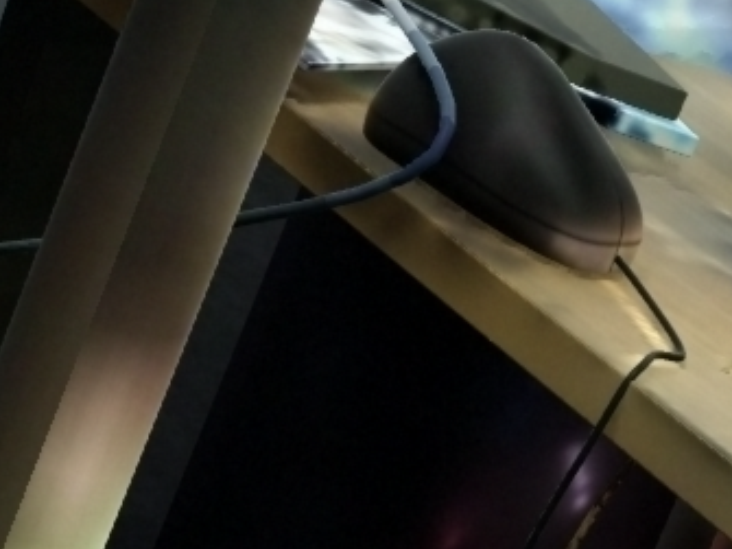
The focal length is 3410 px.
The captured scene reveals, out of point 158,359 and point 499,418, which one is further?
point 499,418

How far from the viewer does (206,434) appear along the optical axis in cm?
252.8

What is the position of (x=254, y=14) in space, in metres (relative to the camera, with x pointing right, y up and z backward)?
(-0.020, 0.046, -0.600)

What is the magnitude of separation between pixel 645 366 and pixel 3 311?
814mm

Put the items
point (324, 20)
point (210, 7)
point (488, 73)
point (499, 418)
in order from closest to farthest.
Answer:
point (210, 7) → point (488, 73) → point (324, 20) → point (499, 418)

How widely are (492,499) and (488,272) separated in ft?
4.581

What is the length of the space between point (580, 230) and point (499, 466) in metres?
1.354

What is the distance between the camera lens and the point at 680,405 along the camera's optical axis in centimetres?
126.4

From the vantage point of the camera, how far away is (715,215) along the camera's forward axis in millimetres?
1528

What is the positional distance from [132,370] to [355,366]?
1936 millimetres

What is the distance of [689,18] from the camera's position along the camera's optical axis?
1783mm

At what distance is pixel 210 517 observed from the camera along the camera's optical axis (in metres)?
2.552

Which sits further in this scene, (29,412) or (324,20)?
(324,20)

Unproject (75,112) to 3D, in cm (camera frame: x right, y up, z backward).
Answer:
(-16.8, 9.4, -198.0)

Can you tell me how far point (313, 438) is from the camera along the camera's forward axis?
257.2 centimetres

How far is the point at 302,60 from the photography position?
4.727ft

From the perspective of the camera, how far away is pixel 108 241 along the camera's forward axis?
0.614m

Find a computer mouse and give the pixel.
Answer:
(521, 145)
